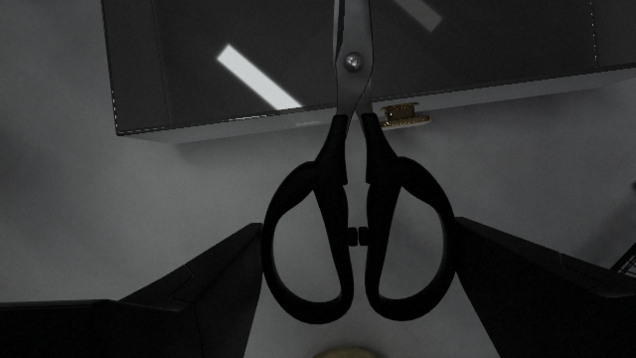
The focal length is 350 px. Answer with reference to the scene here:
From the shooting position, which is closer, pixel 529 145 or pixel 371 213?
pixel 371 213

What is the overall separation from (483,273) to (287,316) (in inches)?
8.30

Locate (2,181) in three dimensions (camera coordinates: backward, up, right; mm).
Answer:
(-271, -2, -243)

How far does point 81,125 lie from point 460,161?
0.29 metres

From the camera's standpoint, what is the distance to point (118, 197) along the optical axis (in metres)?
0.27

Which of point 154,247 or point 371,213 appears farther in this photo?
point 154,247

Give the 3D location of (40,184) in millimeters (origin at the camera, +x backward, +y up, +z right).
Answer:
(-271, -4, -214)

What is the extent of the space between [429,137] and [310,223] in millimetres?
112

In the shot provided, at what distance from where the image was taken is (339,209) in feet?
0.33

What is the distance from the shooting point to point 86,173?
0.27 metres

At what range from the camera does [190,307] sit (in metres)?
0.06

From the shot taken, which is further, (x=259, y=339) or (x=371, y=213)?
(x=259, y=339)

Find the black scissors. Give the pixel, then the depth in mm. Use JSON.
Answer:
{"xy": [379, 166], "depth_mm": 97}

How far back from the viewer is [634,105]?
0.873 ft

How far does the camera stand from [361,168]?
26.9cm

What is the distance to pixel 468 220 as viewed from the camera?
106 mm

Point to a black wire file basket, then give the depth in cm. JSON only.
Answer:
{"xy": [626, 256], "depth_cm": 22.6}

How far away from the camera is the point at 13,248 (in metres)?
0.27

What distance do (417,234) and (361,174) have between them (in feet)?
0.21
